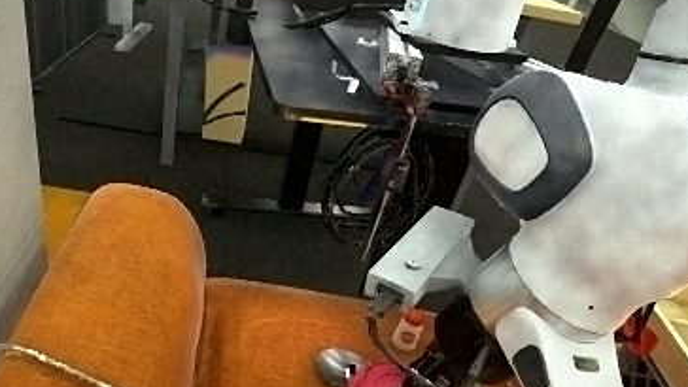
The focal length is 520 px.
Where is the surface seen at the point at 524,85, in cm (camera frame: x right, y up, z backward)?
(11.5, 7.0, -40.2)

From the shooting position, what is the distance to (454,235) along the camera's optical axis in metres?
0.460

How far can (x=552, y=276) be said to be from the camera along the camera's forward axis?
1.220 ft

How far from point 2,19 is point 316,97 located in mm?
380

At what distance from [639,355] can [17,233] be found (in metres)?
0.809

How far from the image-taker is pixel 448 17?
31.81 inches

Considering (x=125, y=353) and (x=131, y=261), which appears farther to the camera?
(x=131, y=261)

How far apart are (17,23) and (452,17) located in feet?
1.867

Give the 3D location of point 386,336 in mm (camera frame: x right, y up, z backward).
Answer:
(53, -215, -783)

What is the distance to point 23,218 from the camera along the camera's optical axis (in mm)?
591

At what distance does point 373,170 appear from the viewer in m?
2.359

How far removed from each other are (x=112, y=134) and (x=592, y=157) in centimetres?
208.2

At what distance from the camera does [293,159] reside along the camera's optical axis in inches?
66.66

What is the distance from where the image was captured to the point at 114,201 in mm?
660

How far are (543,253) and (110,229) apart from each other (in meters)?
0.472

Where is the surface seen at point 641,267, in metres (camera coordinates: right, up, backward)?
(0.163, -0.045, -0.341)

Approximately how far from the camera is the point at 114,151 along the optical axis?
196.8 cm

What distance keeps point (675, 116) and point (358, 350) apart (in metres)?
0.508

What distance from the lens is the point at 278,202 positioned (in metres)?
1.795
